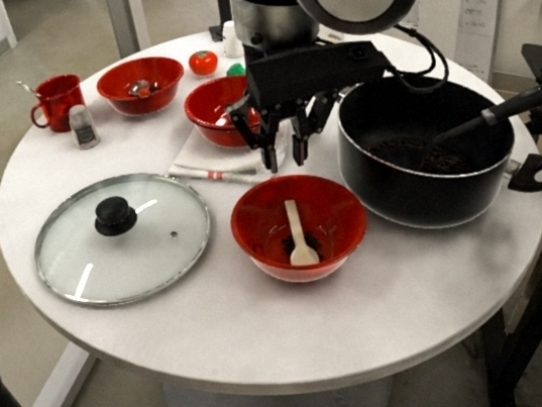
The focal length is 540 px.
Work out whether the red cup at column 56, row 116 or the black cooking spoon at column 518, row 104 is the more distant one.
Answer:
red cup
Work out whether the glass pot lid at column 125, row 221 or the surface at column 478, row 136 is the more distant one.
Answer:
surface at column 478, row 136
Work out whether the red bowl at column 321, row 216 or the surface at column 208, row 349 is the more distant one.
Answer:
red bowl at column 321, row 216
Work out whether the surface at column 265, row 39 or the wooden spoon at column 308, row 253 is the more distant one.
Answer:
wooden spoon at column 308, row 253
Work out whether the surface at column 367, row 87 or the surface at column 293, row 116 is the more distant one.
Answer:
surface at column 367, row 87
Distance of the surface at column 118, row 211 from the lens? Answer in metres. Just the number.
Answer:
0.661
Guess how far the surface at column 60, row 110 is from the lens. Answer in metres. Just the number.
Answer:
0.884
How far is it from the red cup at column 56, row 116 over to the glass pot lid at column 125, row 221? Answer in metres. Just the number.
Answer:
0.340
